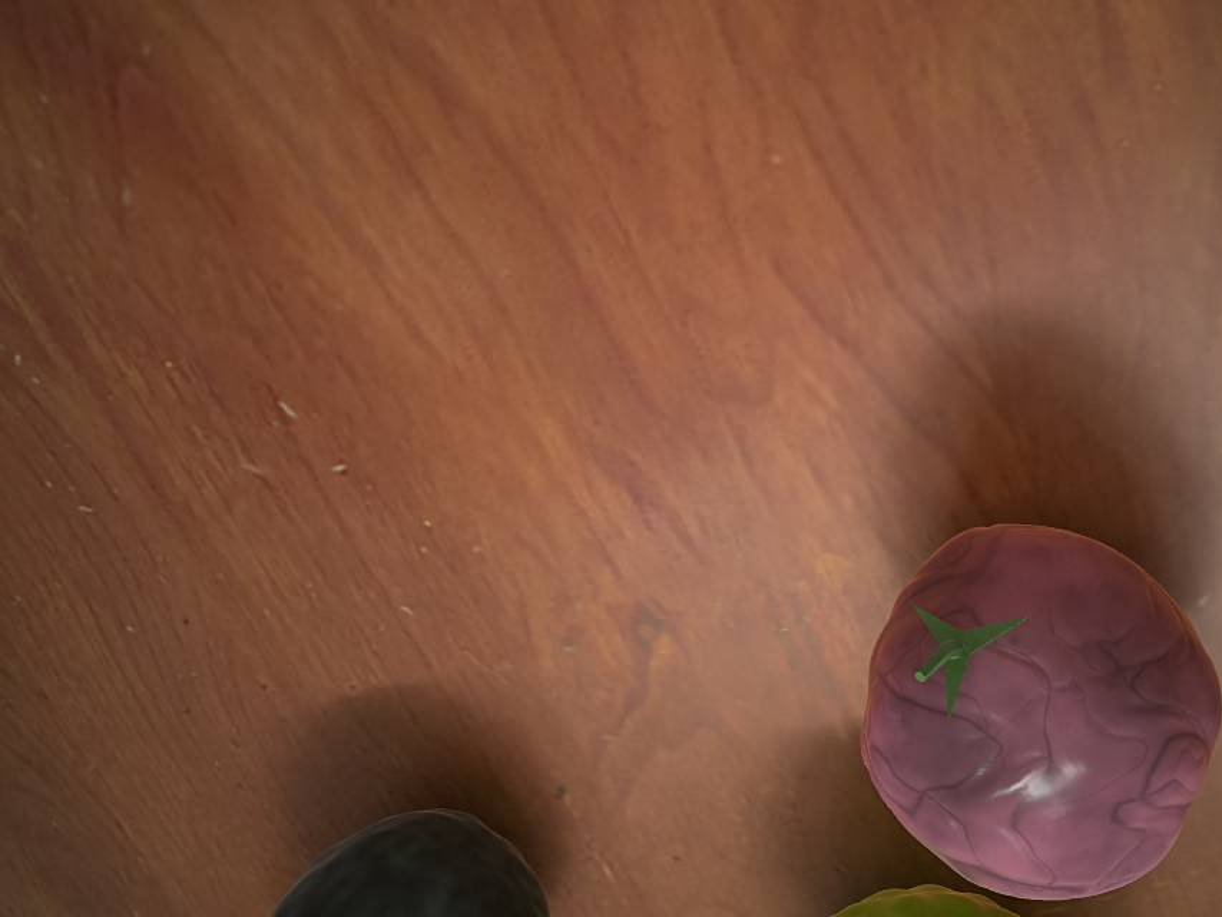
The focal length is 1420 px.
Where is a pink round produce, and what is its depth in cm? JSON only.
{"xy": [1057, 636], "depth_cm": 19.3}
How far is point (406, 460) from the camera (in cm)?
26.7
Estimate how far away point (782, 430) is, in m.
0.243
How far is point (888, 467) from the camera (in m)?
0.241
